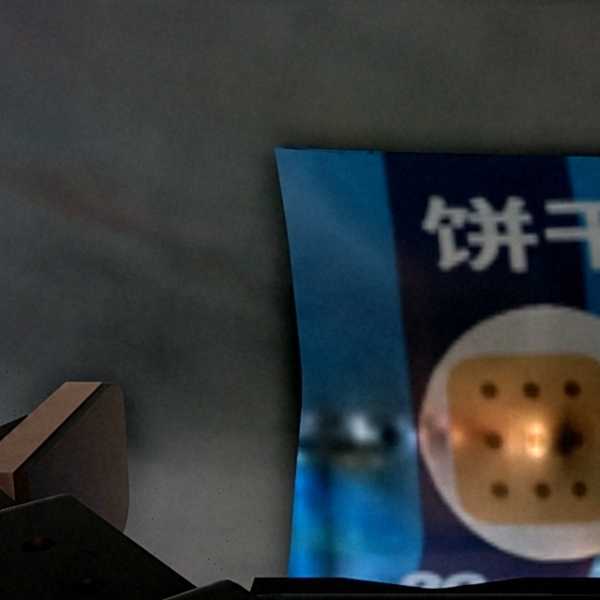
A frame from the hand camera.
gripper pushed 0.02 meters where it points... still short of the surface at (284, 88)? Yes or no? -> no
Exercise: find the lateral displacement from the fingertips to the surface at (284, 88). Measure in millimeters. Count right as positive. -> -21
